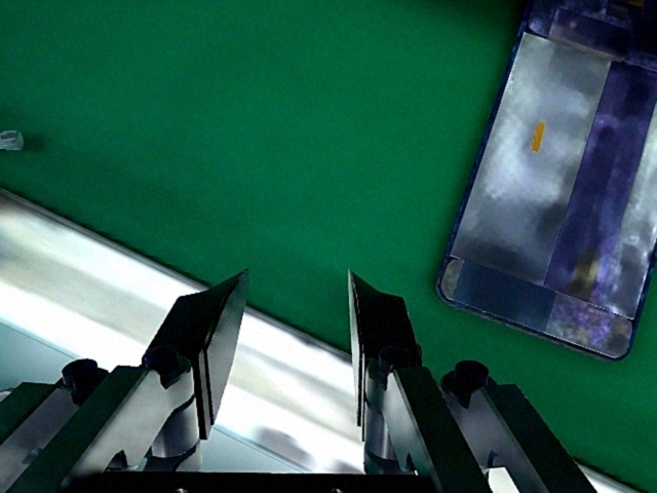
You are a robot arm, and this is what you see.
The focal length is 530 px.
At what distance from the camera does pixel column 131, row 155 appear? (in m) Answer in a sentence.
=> Seen from the camera, pixel column 131, row 155 lies at a depth of 0.211 m.
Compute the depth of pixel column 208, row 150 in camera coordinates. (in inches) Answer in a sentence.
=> Looking through the camera, pixel column 208, row 150 is about 8.3 in away.
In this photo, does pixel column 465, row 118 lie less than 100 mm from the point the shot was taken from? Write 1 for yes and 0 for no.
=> 0
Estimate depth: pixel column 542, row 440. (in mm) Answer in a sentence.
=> The distance from the camera to pixel column 542, row 440 is 68 mm.
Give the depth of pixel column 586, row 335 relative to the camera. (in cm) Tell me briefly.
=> Pixel column 586, row 335 is at a depth of 19.4 cm.
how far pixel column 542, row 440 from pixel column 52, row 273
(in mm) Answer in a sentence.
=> A straight line from pixel column 542, row 440 to pixel column 52, row 273 would be 183 mm long.
